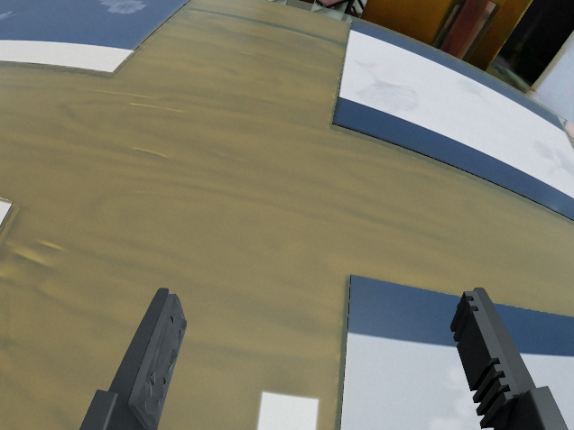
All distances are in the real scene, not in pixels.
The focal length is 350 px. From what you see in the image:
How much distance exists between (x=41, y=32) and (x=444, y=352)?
1.996 ft

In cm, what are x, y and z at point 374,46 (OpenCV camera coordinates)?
(12.6, -25.6, 47.9)

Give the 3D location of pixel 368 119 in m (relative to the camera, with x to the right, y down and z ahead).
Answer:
(0.087, -0.105, 0.365)

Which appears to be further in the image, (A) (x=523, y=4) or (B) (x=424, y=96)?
(A) (x=523, y=4)

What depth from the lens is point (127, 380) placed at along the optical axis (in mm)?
70

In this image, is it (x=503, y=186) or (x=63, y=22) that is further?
(x=63, y=22)

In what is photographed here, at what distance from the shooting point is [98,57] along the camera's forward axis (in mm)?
349

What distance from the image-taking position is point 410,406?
204 millimetres

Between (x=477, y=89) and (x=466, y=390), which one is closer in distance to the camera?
(x=466, y=390)

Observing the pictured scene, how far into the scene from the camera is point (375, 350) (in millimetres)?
224

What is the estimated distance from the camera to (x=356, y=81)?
0.41 m

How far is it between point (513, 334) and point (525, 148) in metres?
0.31

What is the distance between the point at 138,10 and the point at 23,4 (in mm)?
254

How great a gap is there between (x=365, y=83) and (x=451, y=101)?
135mm

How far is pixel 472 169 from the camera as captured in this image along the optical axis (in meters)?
0.36

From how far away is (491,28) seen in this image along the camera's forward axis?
2.157ft

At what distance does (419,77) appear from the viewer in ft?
1.49
